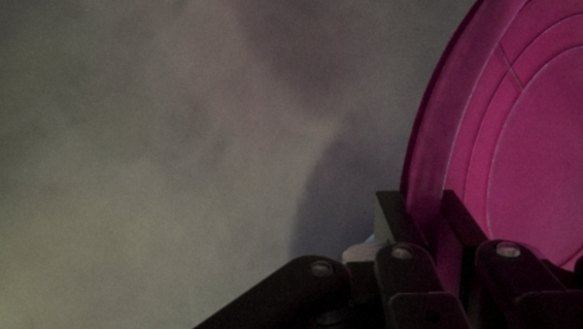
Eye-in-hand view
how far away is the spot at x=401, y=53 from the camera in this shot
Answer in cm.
29.8 cm.

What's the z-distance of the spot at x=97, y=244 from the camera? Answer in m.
0.230 m.

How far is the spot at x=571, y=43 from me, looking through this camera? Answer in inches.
7.5 in.

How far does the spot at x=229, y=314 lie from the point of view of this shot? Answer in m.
0.103 m.

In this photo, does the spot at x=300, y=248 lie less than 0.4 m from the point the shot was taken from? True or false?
True.

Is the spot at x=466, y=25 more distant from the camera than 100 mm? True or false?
True.

